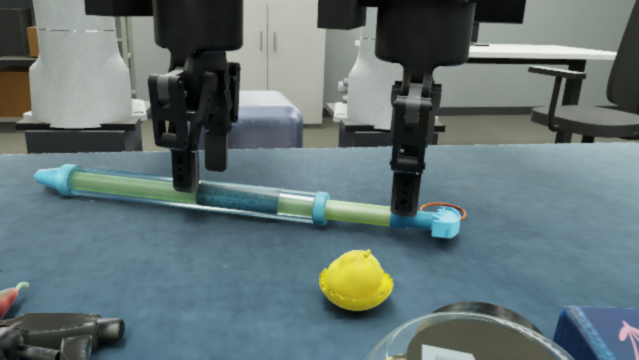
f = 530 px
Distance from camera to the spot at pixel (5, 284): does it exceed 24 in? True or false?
False
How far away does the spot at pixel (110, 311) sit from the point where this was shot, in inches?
13.1 in, roughly.
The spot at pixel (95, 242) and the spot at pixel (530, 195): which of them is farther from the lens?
The spot at pixel (530, 195), I'd say.
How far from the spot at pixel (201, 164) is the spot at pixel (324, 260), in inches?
roughly 11.4 in
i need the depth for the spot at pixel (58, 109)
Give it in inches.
Its depth is about 30.8 in.
